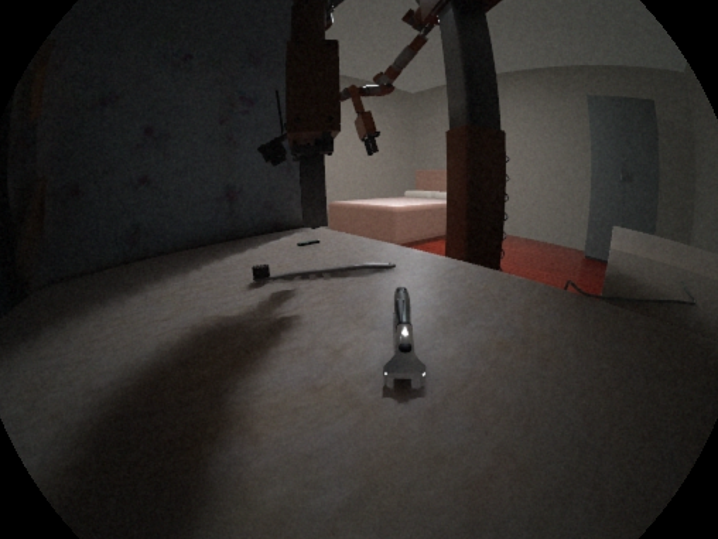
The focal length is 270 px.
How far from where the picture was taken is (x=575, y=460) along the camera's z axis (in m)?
0.066

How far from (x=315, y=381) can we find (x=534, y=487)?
0.121 m

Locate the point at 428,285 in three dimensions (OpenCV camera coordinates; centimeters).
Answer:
(7.2, 1.6, 26.8)

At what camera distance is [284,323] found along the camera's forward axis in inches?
7.97

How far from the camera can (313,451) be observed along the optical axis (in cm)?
9.4

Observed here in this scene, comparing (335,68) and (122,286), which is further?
(122,286)

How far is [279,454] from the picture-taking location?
91 millimetres

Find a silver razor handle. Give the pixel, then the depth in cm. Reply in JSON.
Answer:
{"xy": [413, 368], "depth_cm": 13.3}

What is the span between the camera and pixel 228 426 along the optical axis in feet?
0.336

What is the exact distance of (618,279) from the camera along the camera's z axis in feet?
0.809

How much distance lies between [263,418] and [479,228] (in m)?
0.716

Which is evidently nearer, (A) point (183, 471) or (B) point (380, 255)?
(A) point (183, 471)

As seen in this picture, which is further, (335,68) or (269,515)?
(335,68)

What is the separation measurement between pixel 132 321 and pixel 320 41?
0.307 m

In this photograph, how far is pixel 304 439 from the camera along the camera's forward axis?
100mm

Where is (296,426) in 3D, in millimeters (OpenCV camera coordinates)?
(-29, 73, 107)

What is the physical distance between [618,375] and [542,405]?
0.230 feet

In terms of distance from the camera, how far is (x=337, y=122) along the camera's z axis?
191 millimetres
